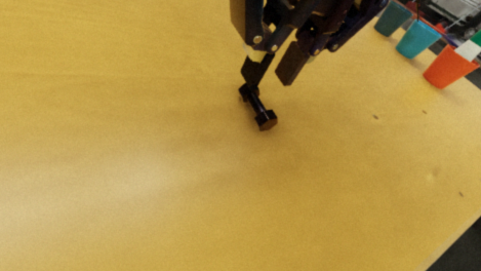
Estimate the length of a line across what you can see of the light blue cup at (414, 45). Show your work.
True span ≈ 10.5 cm
Opposite edges: (407, 57), (428, 26)
Apparent span = sqrt((428 - 407)^2 + (57 - 26)^2) = 37 px
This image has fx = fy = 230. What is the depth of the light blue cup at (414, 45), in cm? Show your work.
Distance = focal length * true span / apparent span = 230 * 10.5 / 37 = 65.3 cm
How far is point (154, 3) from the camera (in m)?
0.299
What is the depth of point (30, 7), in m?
0.209
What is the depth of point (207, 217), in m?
0.149
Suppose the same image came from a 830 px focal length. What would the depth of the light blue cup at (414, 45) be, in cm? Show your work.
Distance = focal length * true span / apparent span = 830 * 10.5 / 37 = 235.5 cm
